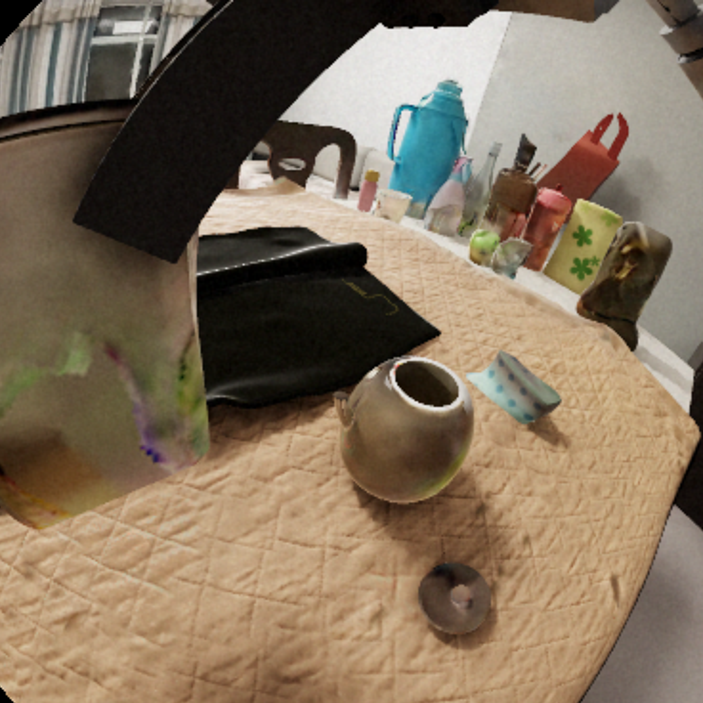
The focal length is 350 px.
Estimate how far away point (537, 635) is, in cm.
16.2
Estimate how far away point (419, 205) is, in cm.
82.2
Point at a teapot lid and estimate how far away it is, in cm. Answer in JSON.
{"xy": [468, 596], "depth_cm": 16.4}
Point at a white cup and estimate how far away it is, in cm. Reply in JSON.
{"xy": [386, 201], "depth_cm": 66.1}
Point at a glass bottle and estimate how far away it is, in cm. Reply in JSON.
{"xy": [470, 211], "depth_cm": 79.8}
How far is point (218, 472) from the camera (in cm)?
20.3
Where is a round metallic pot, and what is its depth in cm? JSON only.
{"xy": [390, 434], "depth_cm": 18.4}
